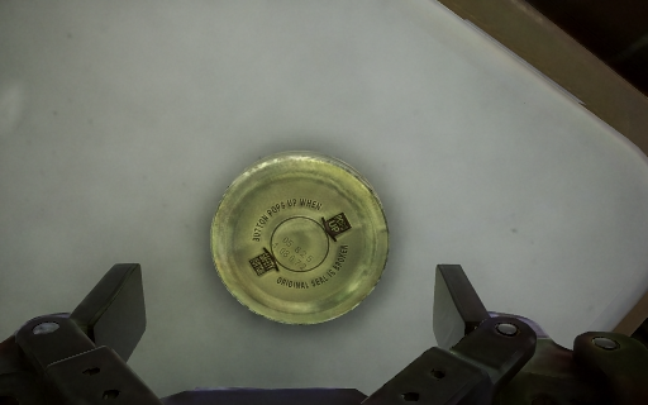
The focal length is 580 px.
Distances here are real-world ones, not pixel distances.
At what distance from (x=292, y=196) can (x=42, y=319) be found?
100mm

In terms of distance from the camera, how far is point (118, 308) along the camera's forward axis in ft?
0.486

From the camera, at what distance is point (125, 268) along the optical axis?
161mm

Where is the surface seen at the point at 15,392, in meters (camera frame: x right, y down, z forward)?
(-0.063, 0.039, 0.120)

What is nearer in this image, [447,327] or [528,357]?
[528,357]

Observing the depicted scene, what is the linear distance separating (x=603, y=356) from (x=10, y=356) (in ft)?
0.396

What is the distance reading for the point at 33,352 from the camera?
0.115m

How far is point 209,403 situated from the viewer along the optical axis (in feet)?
0.338

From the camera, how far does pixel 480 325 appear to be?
0.125 meters

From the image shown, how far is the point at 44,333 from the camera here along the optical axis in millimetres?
122

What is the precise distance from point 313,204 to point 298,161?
17 millimetres

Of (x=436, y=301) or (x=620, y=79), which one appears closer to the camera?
(x=436, y=301)

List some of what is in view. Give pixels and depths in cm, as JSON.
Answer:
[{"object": "round yellow disc", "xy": [324, 265], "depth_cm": 21.6}]

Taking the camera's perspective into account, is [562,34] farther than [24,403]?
Yes

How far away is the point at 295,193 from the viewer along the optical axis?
0.683 ft

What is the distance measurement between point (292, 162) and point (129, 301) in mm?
75

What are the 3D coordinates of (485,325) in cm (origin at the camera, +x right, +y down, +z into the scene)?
(3.5, 2.6, 12.5)

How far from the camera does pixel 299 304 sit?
0.723 feet
